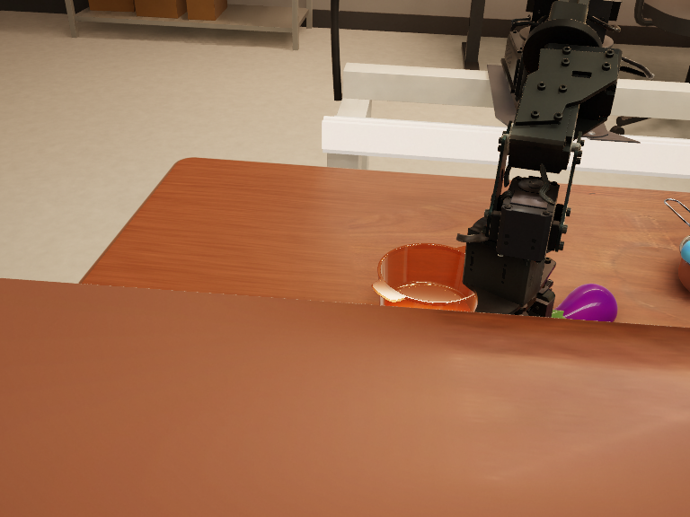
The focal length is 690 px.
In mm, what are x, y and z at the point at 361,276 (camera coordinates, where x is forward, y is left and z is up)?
(600, -15, -16)

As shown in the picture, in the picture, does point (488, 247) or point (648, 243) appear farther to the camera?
point (648, 243)

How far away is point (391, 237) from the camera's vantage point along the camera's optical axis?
65.8 cm

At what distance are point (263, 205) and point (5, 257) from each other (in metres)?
1.43

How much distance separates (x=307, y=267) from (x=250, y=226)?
9.1 cm

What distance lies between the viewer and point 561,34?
0.43 m

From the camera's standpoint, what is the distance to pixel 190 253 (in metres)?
0.63

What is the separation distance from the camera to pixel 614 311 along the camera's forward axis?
550 millimetres

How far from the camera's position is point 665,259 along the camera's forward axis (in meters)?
0.64

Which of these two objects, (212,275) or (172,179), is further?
(172,179)

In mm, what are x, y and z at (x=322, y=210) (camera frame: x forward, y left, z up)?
(700, 22, 49)

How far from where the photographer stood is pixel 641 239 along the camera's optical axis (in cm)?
66.7

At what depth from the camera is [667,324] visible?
21.79 inches

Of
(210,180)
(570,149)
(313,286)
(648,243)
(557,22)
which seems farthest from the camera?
(210,180)

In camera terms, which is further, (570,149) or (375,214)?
(375,214)

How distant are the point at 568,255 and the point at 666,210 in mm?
158

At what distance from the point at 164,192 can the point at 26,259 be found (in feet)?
4.32

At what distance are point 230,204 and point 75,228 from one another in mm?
1458

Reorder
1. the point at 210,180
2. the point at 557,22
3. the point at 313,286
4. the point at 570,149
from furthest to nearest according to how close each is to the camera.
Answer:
1. the point at 210,180
2. the point at 313,286
3. the point at 557,22
4. the point at 570,149

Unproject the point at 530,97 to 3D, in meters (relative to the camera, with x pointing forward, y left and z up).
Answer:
(0.405, -0.110, 0.095)

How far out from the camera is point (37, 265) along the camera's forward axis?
6.021 ft

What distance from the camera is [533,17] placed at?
0.77 metres

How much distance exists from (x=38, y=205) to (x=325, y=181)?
64.57 inches
